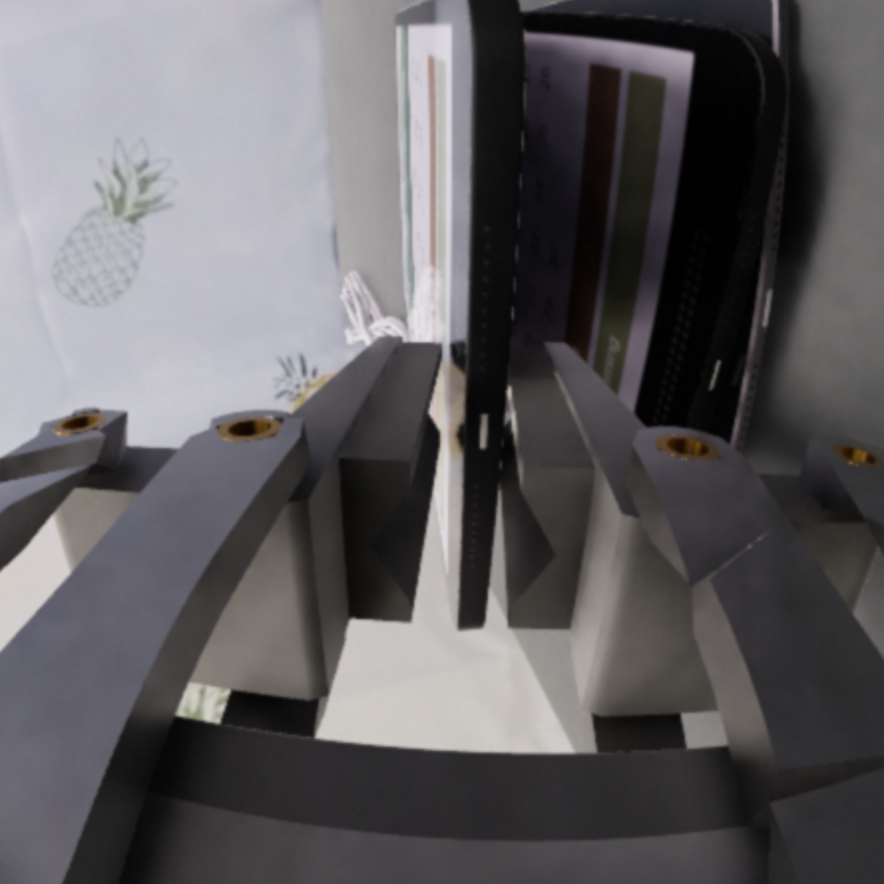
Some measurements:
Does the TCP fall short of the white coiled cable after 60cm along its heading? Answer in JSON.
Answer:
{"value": false}
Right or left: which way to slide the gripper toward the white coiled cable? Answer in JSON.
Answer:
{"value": "left"}
